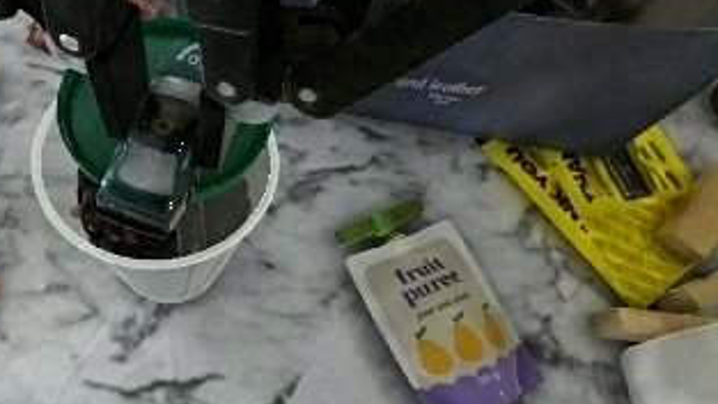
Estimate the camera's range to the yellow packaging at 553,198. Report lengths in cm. 38.8 centimetres
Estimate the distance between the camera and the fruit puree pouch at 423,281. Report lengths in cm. 31.4 centimetres
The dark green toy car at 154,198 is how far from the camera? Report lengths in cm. 13.5 centimetres
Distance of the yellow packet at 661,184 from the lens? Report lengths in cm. 42.4 centimetres
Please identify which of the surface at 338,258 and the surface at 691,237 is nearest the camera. the surface at 338,258
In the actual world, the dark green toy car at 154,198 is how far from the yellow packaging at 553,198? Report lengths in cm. 31.0 centimetres
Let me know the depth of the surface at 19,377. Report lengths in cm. 23.6 centimetres
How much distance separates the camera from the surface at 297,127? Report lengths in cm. 36.2 centimetres
